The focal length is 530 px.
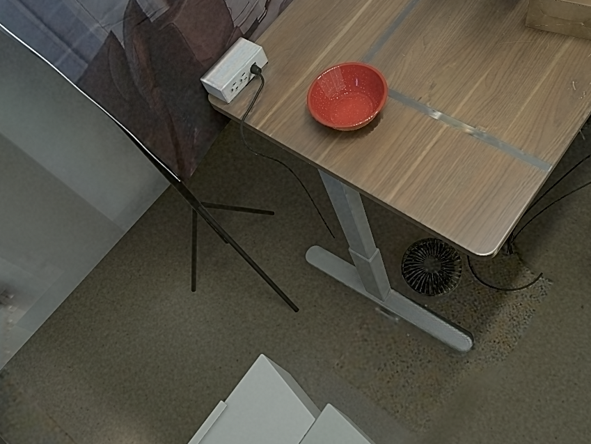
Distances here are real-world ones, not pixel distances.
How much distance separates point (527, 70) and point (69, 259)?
68.45 inches

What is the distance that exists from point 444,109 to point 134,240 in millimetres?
1516

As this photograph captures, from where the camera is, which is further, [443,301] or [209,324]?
[209,324]

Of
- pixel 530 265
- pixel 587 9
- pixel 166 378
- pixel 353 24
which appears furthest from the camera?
pixel 166 378

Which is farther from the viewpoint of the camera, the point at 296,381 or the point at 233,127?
the point at 233,127

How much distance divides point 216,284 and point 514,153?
1.311 metres

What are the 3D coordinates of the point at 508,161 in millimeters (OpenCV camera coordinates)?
(402, -115, 973)

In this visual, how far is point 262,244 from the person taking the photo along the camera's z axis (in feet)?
6.708

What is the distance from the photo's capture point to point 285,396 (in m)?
1.466

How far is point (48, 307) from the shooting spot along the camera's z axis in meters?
2.124

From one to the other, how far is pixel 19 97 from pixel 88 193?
17.15 inches

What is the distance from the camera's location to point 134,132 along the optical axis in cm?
112.1

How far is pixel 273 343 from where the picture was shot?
6.073ft

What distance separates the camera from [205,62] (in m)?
1.217

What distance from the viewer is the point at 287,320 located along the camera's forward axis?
1875 millimetres

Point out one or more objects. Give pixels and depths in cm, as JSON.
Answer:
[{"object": "red bowl", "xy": [345, 102], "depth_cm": 113.4}, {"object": "white power strip box", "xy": [228, 70], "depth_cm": 119.9}, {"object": "brown cardboard package", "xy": [560, 4], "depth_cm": 101.1}, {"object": "floor fan", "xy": [425, 270], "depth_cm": 173.0}]

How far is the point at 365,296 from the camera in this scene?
1820 millimetres

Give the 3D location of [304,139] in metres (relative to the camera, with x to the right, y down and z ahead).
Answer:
(0.021, -0.171, 1.120)
